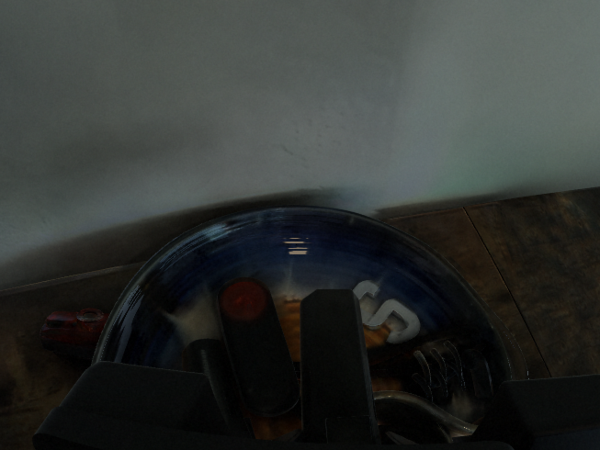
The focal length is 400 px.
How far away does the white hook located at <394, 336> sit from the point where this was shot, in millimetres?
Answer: That's 278 mm.
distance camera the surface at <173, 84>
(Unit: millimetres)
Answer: The depth is 193 mm.
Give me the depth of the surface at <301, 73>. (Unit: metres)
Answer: 0.211 m.
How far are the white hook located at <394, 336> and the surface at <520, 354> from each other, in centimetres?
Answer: Roughly 9.3 cm.
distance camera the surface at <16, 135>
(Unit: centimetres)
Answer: Estimated at 17.9 cm.
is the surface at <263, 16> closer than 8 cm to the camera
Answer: no
